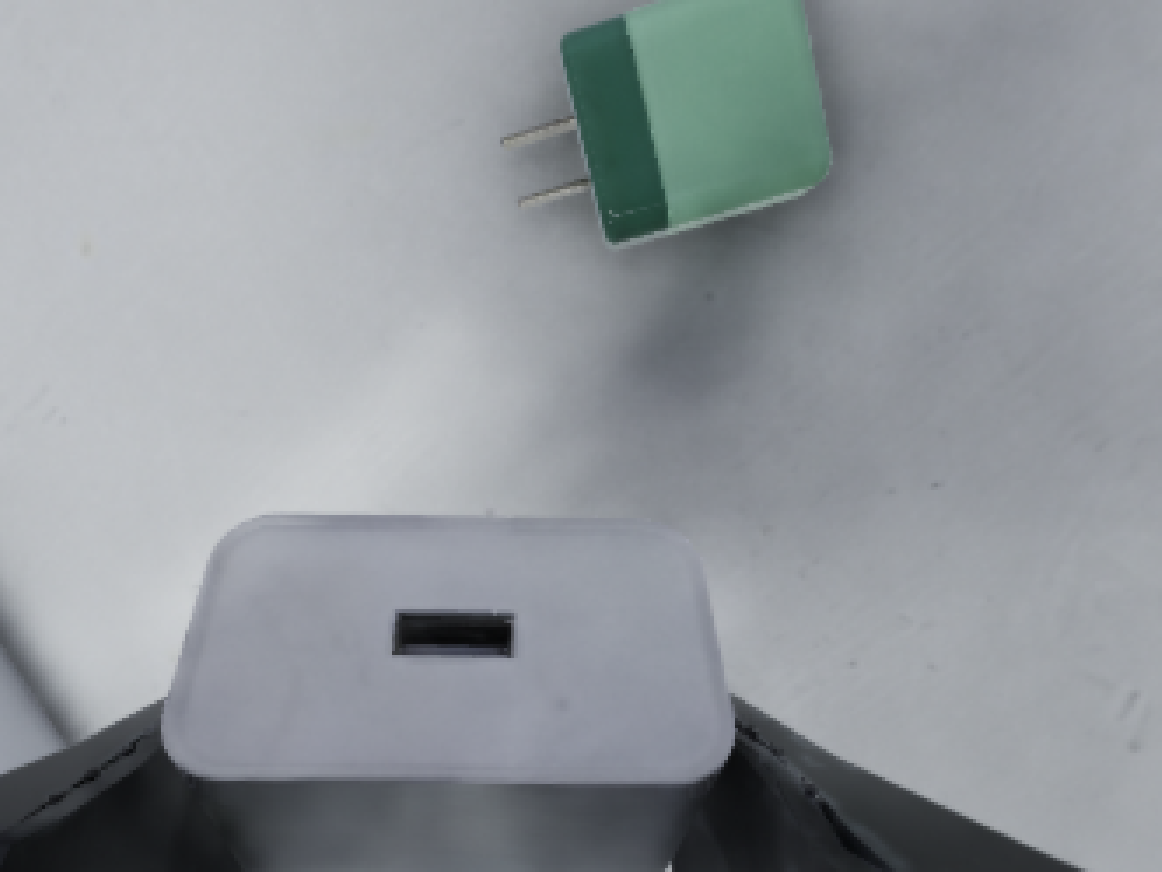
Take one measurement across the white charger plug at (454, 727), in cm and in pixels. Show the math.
True size ≈ 5.4 cm
Edge pixels: (161, 723), (734, 732)
Size in pixels = sqrt((734 - 161)^2 + (732 - 723)^2) = 573 px
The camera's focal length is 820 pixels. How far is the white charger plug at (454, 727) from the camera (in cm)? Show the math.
Distance from the camera = focal length * true size / size in pixels = 820 * 5.4 / 573 = 7.7 cm
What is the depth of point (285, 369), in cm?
20.5
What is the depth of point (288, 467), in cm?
21.0
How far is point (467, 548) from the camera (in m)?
0.091
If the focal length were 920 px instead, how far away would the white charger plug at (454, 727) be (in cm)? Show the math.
Distance from the camera = focal length * true size / size in pixels = 920 * 5.4 / 573 = 8.7 cm
